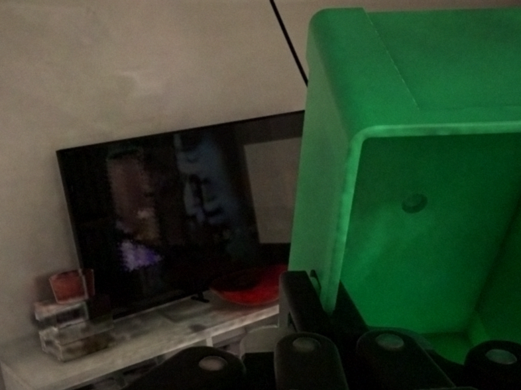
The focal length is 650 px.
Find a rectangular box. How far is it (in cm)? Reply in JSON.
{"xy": [50, 332], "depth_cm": 197.0}
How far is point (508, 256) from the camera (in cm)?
20.6
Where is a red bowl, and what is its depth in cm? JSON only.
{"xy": [247, 293], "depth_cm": 209.3}
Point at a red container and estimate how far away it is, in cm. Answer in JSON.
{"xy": [61, 284], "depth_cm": 194.1}
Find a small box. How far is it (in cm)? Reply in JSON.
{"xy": [50, 306], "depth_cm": 196.8}
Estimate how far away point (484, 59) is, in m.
0.135
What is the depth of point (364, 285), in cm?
22.0
